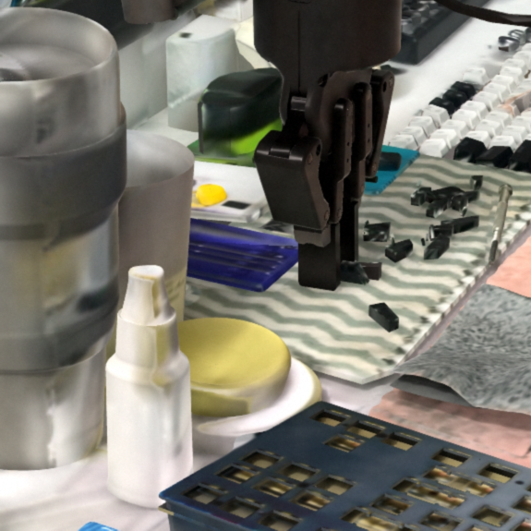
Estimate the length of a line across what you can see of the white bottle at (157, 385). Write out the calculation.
Actual size ≈ 3.6 cm
Opposite edges: (106, 387), (190, 385)
Size in pixels = √((190 − 106)² + (387 − 385)²) = 84 px
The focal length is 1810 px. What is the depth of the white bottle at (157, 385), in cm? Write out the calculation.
Distance = focal length × actual size / size in pixels = 1810 × 3.6 / 84 = 77.6 cm
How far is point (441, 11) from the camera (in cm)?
135.9
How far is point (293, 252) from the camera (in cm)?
100.6
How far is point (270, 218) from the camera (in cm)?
104.8
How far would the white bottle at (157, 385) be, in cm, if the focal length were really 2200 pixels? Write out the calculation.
Distance = focal length × actual size / size in pixels = 2200 × 3.6 / 84 = 94.3 cm
